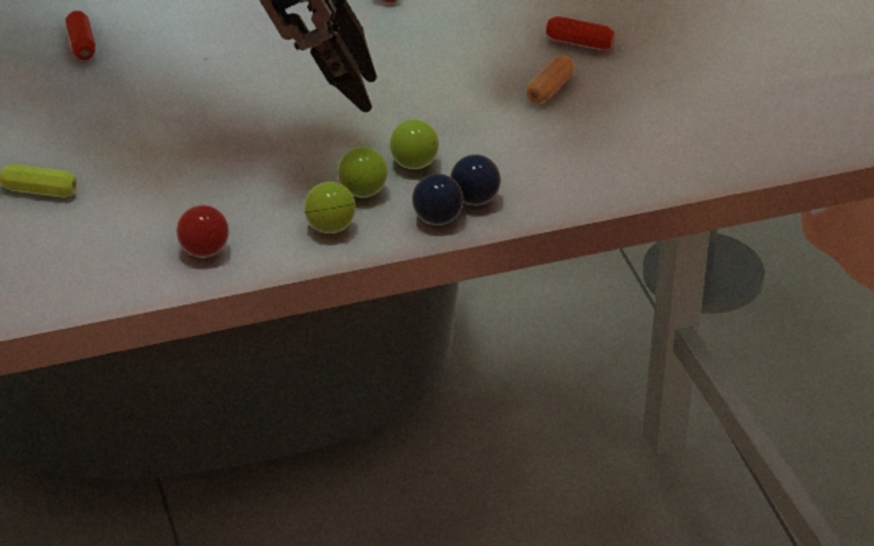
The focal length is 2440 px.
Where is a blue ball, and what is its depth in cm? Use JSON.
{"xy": [434, 201], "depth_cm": 161.9}
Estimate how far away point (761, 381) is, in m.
2.67
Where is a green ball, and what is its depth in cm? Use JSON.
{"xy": [421, 137], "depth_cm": 167.0}
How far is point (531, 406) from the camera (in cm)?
262.6
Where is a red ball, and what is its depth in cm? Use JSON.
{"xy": [200, 234], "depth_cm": 158.5}
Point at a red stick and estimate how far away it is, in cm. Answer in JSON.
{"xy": [572, 33], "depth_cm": 181.2}
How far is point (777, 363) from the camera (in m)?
2.69
